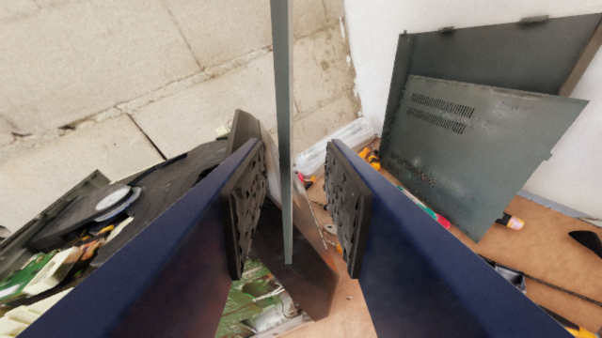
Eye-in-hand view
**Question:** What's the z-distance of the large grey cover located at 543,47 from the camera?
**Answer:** 28.6 cm

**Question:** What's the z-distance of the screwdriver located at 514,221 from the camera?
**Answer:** 34.7 cm

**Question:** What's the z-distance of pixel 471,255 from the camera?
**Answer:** 2.5 cm

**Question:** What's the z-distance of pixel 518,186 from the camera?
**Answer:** 29.7 cm

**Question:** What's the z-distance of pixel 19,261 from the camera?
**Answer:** 24.2 cm

